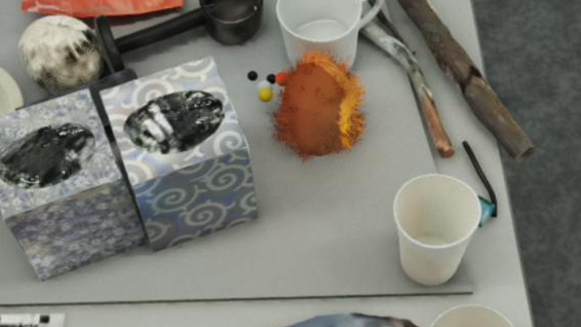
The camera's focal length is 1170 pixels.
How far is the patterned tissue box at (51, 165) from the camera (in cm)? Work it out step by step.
Real size ≈ 16.5 cm
Edges: (30, 106), (88, 265)
Size in pixels = sqrt((88 - 30)^2 + (265 - 106)^2) = 169 px
Distance from the camera = focal length * real size / size in pixels = 1170 * 16.5 / 169 = 114.2 cm
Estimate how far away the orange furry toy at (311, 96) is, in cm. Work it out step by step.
Real size ≈ 10.4 cm
Edges: (303, 53), (324, 155)
Size in pixels = sqrt((324 - 303)^2 + (155 - 53)^2) = 104 px
Distance from the camera = focal length * real size / size in pixels = 1170 * 10.4 / 104 = 117.0 cm
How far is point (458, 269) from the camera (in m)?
1.134
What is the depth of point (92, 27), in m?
1.302
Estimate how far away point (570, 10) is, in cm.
223.4
